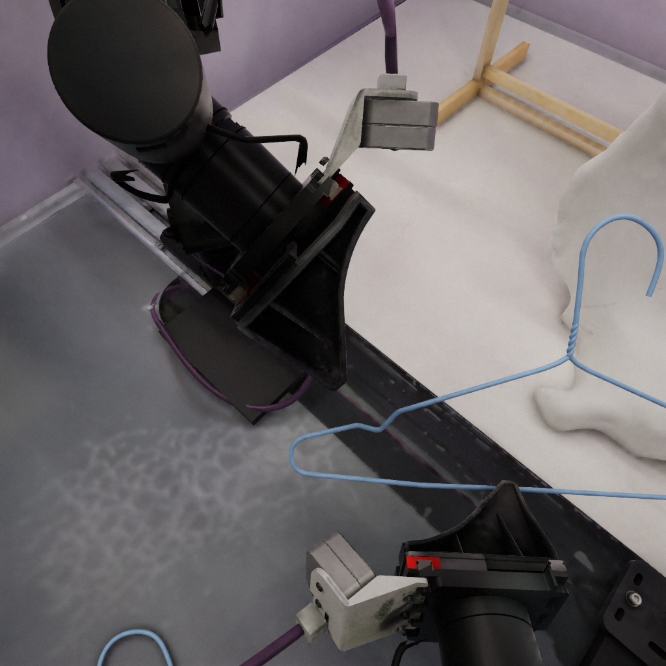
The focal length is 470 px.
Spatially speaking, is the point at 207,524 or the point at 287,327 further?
the point at 207,524

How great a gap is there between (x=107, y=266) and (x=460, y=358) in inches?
17.92

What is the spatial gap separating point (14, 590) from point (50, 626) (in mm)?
50

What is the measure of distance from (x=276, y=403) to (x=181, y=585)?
0.613ft

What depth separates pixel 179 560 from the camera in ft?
1.436

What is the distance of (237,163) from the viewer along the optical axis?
0.851 ft

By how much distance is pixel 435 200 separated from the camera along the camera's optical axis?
2.177 feet

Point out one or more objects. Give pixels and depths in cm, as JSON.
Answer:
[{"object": "blue hanger", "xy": [145, 631], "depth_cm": 40.5}, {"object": "wooden clothes rack", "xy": [483, 66], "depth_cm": 73.0}]

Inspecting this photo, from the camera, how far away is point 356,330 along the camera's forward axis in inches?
22.15

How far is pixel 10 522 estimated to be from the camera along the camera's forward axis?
1.490 ft

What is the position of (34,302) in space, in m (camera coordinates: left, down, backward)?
(0.367, -0.037, -0.574)

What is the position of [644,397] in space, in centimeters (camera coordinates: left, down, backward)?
(-23.1, 4.8, -34.8)

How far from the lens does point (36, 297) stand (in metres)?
0.578

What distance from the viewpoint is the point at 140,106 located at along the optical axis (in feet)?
0.607

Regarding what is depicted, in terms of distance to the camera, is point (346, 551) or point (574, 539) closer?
point (346, 551)

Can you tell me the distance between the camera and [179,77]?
0.607 feet

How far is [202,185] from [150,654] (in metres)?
0.395

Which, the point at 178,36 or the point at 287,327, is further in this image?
the point at 287,327
